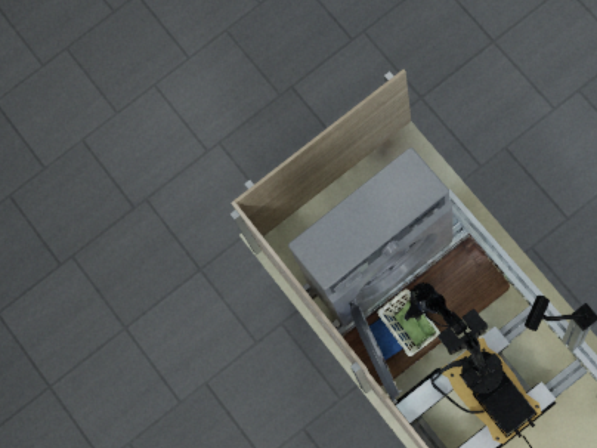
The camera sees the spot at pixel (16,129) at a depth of 483 centimeters.
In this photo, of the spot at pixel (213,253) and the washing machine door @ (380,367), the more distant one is the spot at pixel (213,253).
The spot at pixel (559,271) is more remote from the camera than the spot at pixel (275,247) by 62 centimeters.
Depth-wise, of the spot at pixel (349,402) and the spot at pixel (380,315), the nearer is the spot at pixel (380,315).
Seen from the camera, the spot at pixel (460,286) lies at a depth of 368 centimeters.
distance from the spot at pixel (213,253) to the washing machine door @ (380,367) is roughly 141 centimeters
